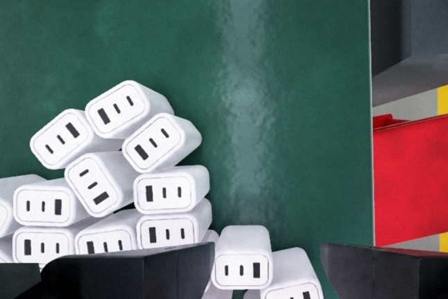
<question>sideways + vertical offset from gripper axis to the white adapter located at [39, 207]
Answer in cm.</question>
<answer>left: 16.1 cm; up: 1.5 cm</answer>
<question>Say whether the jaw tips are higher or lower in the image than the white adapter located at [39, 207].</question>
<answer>lower</answer>
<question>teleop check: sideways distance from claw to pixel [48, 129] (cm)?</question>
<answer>left: 15.3 cm</answer>
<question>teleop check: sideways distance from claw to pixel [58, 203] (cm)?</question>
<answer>left: 14.7 cm</answer>
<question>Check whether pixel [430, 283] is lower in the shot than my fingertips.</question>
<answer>yes</answer>
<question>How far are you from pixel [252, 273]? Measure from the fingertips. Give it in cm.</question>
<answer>4.7 cm</answer>
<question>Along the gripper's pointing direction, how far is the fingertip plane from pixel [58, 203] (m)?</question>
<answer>0.034 m</answer>
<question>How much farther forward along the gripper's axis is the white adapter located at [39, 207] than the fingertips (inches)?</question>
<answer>1.3 in</answer>
